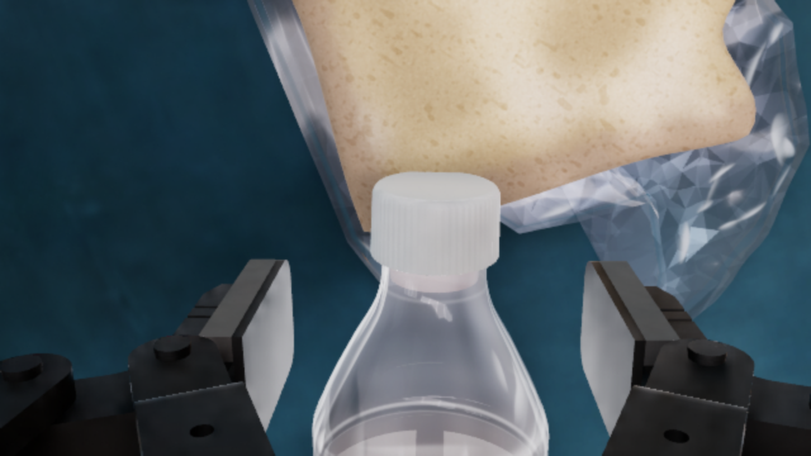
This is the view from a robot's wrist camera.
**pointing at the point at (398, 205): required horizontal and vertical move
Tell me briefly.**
Move 9 millimeters to the left and 11 millimeters up.

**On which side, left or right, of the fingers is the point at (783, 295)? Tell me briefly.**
Right, no doubt.

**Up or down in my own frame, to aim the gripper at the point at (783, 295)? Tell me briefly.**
You'd move down.

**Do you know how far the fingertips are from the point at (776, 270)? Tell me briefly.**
Something like 125 millimeters.

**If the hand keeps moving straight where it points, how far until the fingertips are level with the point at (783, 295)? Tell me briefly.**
It's 78 millimeters.

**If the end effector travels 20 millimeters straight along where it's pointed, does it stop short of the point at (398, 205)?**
Yes

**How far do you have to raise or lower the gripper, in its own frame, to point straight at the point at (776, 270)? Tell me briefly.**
It's 19 millimeters down in the gripper's frame.

